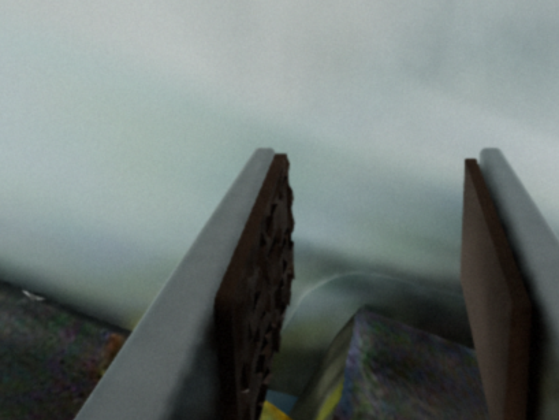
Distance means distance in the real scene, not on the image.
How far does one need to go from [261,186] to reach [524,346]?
0.157 feet

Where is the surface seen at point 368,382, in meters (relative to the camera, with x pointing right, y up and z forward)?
(0.023, -0.042, 0.169)

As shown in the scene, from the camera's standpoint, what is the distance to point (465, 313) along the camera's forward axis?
182 millimetres

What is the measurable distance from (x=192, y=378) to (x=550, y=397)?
0.04 metres

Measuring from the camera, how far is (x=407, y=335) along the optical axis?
7.20 inches

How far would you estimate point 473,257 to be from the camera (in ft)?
0.35

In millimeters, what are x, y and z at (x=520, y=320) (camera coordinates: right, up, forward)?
(27, -12, 74)

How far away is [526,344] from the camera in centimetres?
7.5

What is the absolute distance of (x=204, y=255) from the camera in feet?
0.28

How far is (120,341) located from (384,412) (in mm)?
79

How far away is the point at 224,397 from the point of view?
0.08 metres

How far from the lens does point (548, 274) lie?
0.08 metres

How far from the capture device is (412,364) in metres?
0.18

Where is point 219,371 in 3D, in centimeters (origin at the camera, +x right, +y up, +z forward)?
(-0.6, -1.8, 8.2)

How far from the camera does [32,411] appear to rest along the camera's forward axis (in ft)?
0.65
